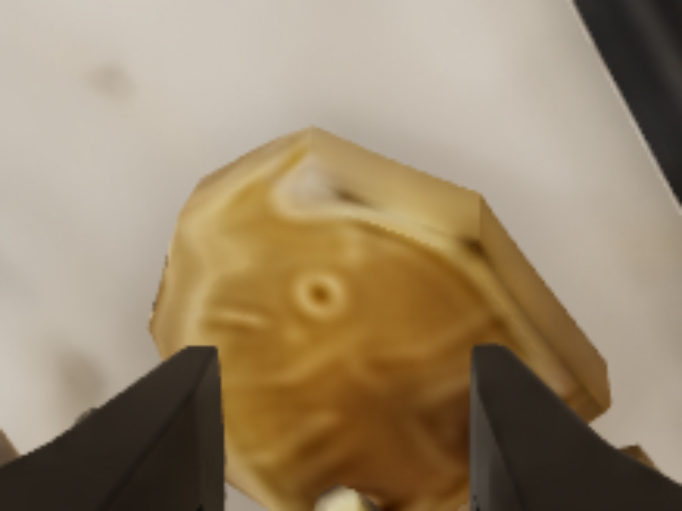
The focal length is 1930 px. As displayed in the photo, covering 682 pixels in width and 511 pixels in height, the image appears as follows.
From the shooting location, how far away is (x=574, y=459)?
121mm

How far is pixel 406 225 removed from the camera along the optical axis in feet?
0.55

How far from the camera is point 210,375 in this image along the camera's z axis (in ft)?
0.50

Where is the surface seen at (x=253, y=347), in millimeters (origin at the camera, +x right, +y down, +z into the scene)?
(-8, 8, 177)

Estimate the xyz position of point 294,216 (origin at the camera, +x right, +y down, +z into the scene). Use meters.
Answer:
(-0.004, -0.003, 0.169)

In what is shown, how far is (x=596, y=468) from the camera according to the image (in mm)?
119

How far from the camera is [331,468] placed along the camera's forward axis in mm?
183

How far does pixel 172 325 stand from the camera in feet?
0.58

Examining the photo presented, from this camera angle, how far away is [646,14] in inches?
6.20

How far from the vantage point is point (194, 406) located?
0.14 metres

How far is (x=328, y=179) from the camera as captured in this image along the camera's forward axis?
0.17 metres
